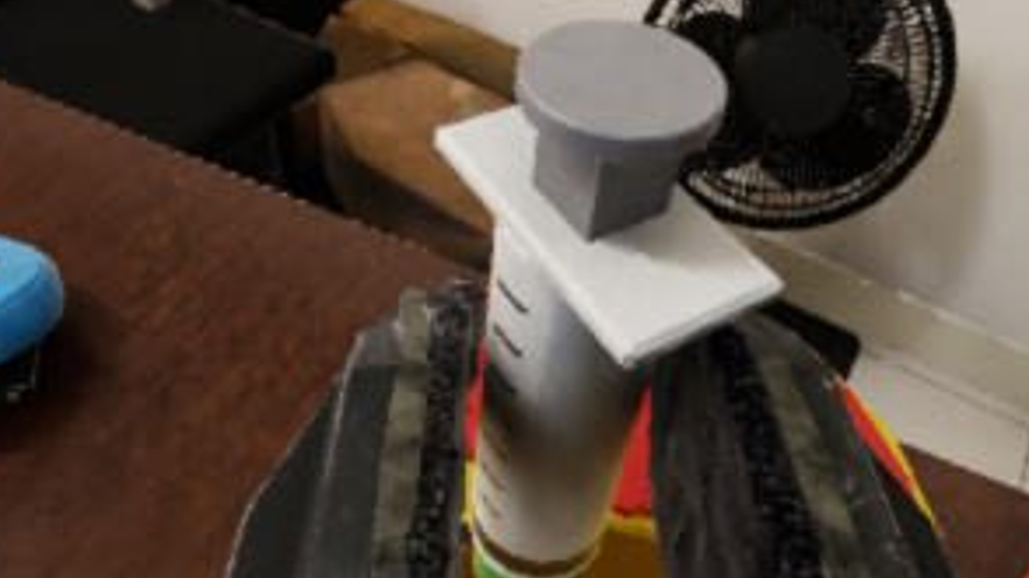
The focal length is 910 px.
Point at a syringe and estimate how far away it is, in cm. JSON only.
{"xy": [596, 320], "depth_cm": 8.1}
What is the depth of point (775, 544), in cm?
7.0
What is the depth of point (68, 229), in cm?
34.4
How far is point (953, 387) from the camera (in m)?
1.275
